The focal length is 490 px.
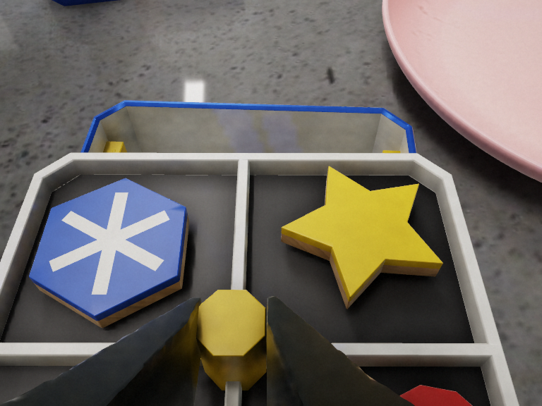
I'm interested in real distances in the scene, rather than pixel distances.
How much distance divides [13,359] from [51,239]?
2.7cm

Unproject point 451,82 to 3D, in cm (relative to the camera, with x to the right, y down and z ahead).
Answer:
(9.1, -6.1, 24.6)

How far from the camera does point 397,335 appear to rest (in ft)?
0.356

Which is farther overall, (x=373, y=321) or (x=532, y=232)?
(x=532, y=232)

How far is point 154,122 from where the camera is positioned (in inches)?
7.55

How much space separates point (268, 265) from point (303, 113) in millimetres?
82

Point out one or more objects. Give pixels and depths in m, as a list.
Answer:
- star (357,224): 0.116 m
- snowflake cookie (90,274): 0.108 m

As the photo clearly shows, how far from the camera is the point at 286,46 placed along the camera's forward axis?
278 mm

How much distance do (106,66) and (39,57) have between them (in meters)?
0.040

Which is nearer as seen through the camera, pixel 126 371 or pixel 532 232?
pixel 126 371

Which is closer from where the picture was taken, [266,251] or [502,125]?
[266,251]

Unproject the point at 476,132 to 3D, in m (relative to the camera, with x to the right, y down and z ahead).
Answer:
(0.082, -0.028, 0.196)

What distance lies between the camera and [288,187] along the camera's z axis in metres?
0.134

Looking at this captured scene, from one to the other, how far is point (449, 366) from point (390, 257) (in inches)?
1.02

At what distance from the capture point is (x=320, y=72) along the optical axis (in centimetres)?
26.4

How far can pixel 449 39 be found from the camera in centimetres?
26.8

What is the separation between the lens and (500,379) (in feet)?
0.317

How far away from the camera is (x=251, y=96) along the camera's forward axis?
25.4cm
